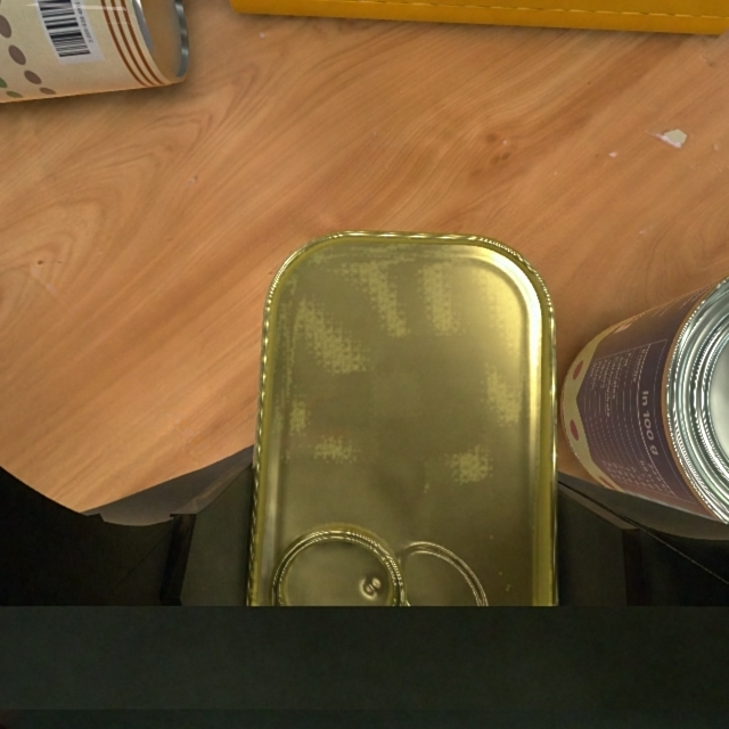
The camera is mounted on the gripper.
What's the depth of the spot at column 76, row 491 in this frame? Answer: 280 mm.
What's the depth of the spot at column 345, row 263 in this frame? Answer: 111 mm.
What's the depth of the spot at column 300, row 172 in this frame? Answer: 287 mm.
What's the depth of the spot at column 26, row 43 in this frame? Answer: 245 mm.
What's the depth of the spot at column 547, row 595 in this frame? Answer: 100 mm.
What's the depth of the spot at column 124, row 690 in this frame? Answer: 17 mm.
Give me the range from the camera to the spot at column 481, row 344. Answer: 108 mm.
